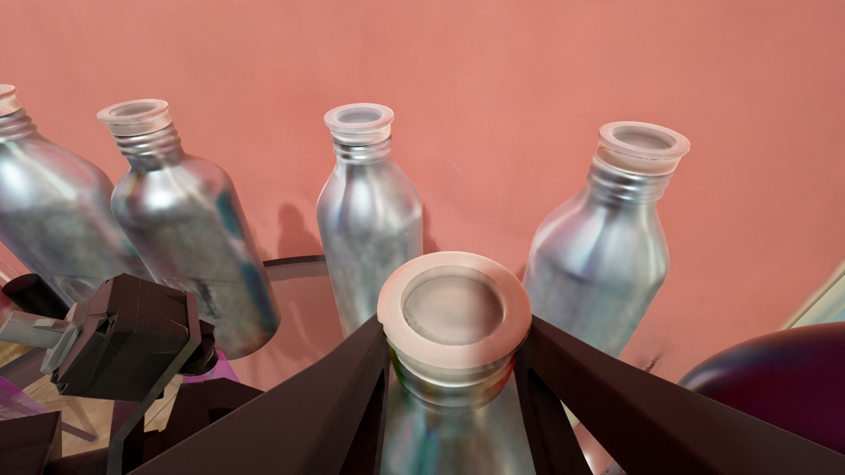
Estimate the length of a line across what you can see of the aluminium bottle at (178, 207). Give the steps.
True size ≈ 18.9 cm
Endpoints: (132, 135), (266, 343)
Apparent size = √((266 - 132)² + (343 - 135)²) = 247 px
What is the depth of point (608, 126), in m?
0.158
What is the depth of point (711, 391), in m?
0.084
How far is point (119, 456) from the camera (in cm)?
10.4
